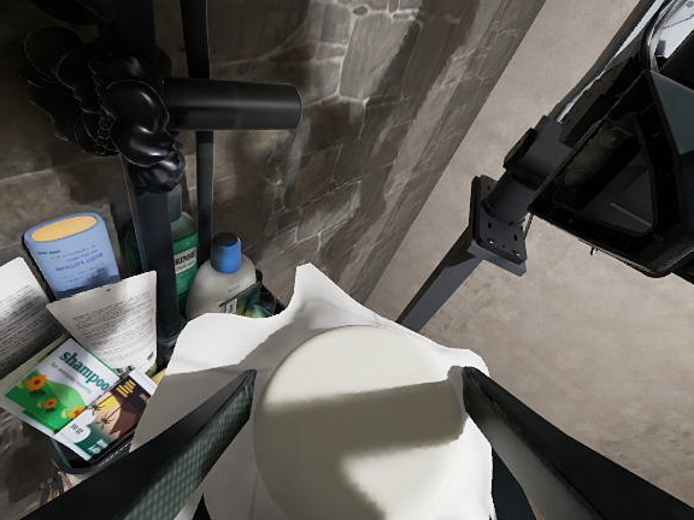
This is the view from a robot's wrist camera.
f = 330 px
If you stretched a string from the white bottle at column 215, row 285 straight to the brown sachet at column 83, row 431, how long would it be, in cm? No need to be exact.

Straight line: 18cm.

which is deeper the green sachet at column 65, row 385 or the white bottle at column 215, row 285

My answer is the white bottle.

which of the spot at column 654, row 158 and the brown sachet at column 83, row 431 does the camera see from farther away

The brown sachet at column 83, row 431 is further.

Quick one: depth of the spot at column 427, row 153, in cm? No need to be exact.

That's 98cm.

From the camera's point of view, is the spot at column 190, row 309 or the spot at column 81, row 477 farther away?

The spot at column 190, row 309, it's more distant.

Would you say the spot at column 264, row 77 lies more than 50cm from where the camera is? Answer yes or no.

no

